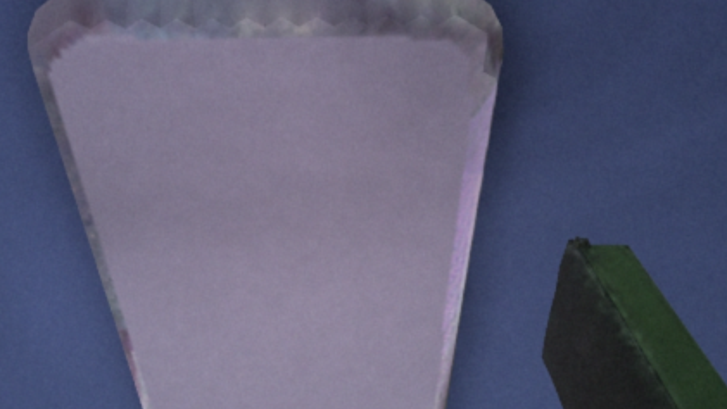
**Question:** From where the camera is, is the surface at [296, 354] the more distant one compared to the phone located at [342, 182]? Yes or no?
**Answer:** yes

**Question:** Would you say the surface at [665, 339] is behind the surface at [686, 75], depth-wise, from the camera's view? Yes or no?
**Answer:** no

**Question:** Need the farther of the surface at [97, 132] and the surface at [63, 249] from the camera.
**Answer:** I think the surface at [63, 249].

